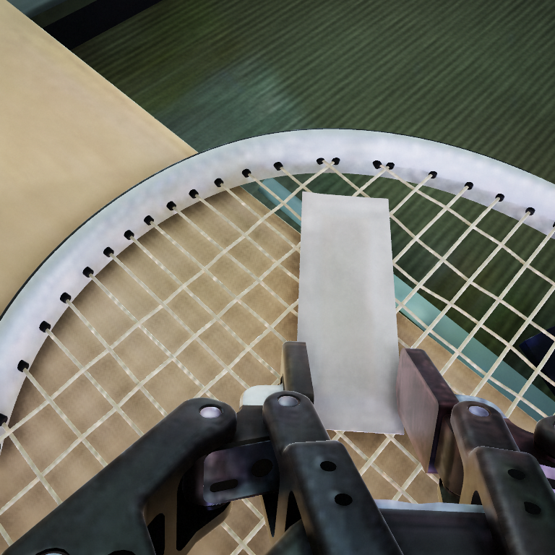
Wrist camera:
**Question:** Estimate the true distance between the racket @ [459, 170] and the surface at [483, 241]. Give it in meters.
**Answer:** approx. 1.018 meters

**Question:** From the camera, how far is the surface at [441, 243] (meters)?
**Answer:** approx. 1.146 meters

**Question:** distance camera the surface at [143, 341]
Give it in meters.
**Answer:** approx. 0.192 meters

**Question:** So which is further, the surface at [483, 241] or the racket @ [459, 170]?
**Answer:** the surface at [483, 241]

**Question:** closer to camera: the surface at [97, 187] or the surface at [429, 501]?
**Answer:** the surface at [429, 501]

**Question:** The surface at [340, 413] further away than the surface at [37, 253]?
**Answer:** no

